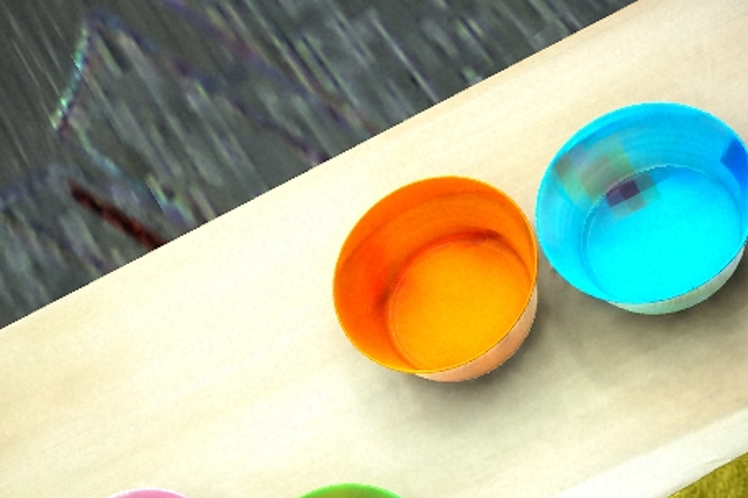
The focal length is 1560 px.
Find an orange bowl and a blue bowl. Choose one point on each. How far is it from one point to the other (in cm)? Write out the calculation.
Orange bowl: pixel (454, 276), depth ≈ 90.3 cm
Blue bowl: pixel (648, 194), depth ≈ 87.7 cm
Offset in the image plane ≈ 11.7 cm
Depth offset = 90.3 - 87.7 = 2.6 cm
Distance = √(offset in the image plane² + depth offset²) = √(11.7² + 2.6²) = 12.0 cm
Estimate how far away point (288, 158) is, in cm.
218.2
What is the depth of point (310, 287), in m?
0.940
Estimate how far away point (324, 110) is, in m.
2.189
